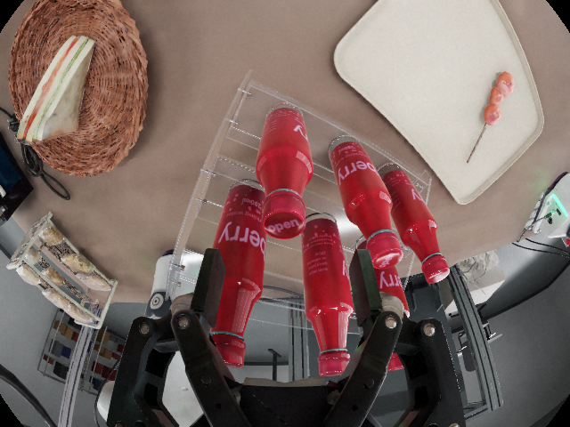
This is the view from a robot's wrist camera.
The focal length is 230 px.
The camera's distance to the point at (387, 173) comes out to 304 mm.
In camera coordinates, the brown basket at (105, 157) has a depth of 262 mm.
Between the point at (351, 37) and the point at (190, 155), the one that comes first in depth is the point at (351, 37).
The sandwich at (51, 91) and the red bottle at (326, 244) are 382 mm apart.
